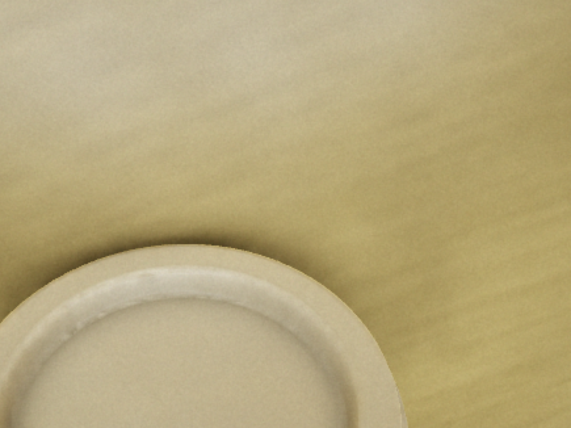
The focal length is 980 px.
[request] Checking: how far is the point at (541,0) from my camera right now? Report lengths in m. Reply in plain English.
[reply] Estimated at 0.119 m.
[request] need distance the point at (190,167) to the point at (541,0)
Report lengths in m. Reply in plain English.
[reply] Estimated: 0.047 m.
[request] How far from the point at (219,28) is the point at (40,348)? Report lengths in m. Reply in plain English.
[reply] Straight line: 0.043 m.
